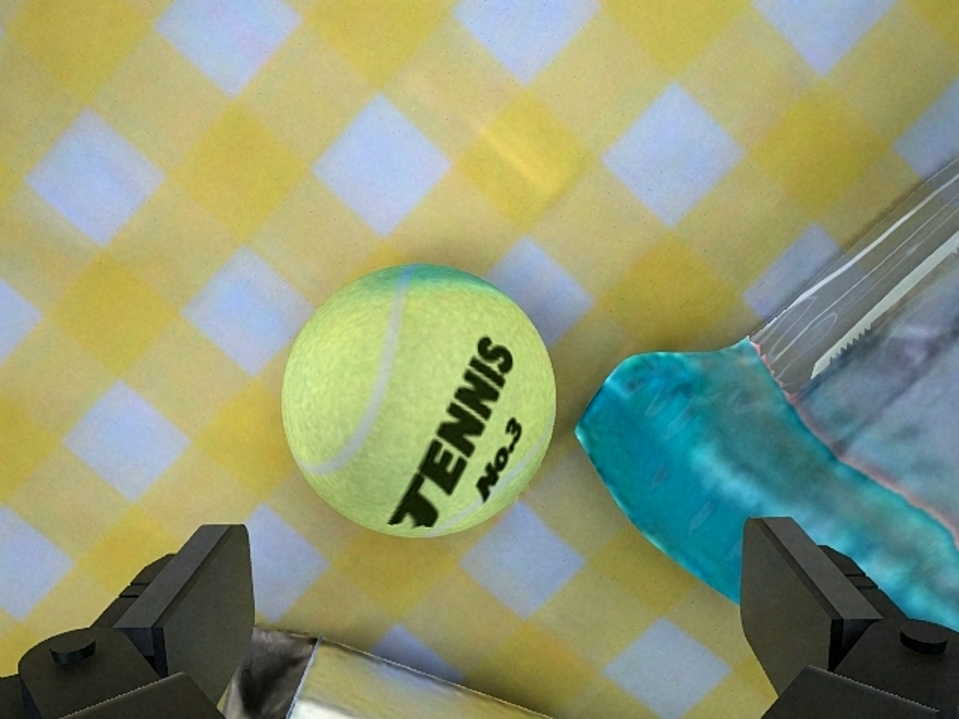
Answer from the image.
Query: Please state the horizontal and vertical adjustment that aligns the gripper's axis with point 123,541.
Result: Move the gripper 0.110 m to the left and 0.038 m down.
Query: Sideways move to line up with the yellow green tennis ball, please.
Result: Probably 0.022 m to the left.
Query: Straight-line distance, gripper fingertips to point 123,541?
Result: It measures 0.147 m.
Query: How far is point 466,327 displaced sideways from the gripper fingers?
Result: It's 0.006 m to the left.
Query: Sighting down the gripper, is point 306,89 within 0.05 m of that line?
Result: no
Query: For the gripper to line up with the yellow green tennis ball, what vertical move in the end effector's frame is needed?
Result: 0.019 m up in the tool frame.
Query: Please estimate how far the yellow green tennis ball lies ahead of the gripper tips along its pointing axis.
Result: Roughly 0.024 m ahead of the tips.
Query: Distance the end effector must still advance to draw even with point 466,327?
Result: 0.035 m along the approach axis.
